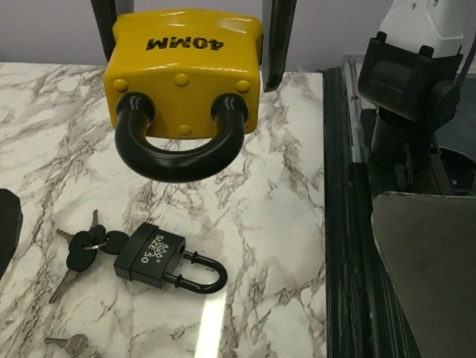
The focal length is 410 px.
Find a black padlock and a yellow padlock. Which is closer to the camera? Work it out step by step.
Black padlock: at (153, 251), depth ≈ 38.9 cm
Yellow padlock: at (146, 77), depth ≈ 11.2 cm
Comparison: 11.2 < 38.9
Closer to the camera: yellow padlock
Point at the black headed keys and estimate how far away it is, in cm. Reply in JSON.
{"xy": [87, 246], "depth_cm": 40.6}
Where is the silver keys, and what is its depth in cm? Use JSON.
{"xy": [82, 357], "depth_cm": 33.5}
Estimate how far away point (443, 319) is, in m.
0.09
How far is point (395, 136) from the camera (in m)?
0.44
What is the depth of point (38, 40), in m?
0.82
